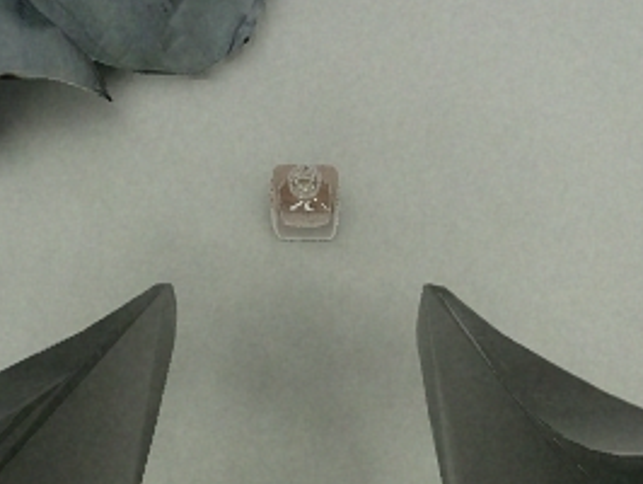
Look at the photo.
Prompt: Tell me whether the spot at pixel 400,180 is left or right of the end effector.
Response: Right.

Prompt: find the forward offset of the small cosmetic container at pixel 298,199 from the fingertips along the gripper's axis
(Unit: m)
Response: 0.063 meters.

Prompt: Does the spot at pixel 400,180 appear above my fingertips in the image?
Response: Yes.

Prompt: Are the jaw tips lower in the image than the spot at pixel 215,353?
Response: No.

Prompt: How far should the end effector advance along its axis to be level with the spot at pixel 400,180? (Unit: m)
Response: 0.101 meters.

